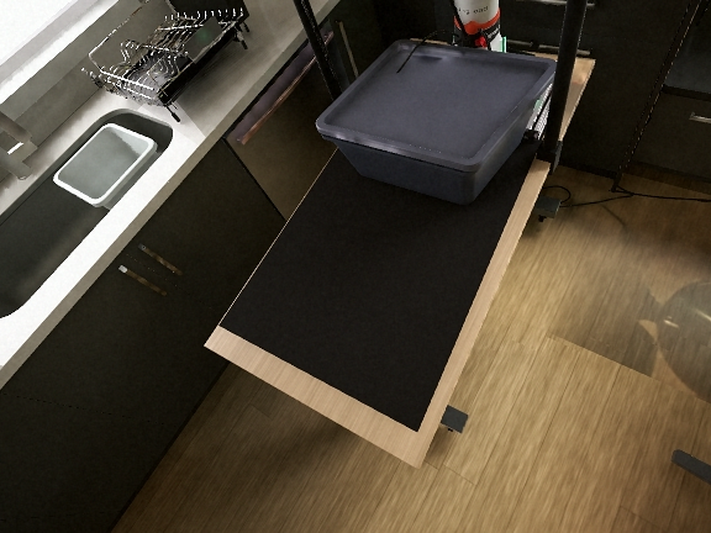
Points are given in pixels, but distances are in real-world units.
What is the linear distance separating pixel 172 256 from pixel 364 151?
74.7 cm

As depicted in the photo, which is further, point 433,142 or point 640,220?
point 640,220

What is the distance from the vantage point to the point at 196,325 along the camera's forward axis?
5.177 ft

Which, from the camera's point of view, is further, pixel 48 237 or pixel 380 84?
pixel 48 237

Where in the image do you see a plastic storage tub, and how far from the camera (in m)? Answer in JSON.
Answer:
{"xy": [401, 172], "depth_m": 1.047}

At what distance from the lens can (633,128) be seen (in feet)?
4.879

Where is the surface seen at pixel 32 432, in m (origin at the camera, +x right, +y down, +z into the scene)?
(-0.912, 0.472, 1.221)

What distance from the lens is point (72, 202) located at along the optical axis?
153.0cm

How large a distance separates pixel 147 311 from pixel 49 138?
735 mm

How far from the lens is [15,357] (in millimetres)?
1086

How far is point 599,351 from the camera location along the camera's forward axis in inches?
59.98

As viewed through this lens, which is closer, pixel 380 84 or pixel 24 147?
pixel 380 84

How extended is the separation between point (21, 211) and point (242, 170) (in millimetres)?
722

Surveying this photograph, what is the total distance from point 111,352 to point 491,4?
1472 millimetres

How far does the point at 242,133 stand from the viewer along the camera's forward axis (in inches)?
54.78

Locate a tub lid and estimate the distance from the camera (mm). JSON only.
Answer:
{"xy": [383, 105], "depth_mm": 1031}

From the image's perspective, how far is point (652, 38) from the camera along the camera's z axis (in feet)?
3.968

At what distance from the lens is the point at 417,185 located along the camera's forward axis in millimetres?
1076

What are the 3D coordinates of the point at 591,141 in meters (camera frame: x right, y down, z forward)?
(0.976, -0.515, 1.638)
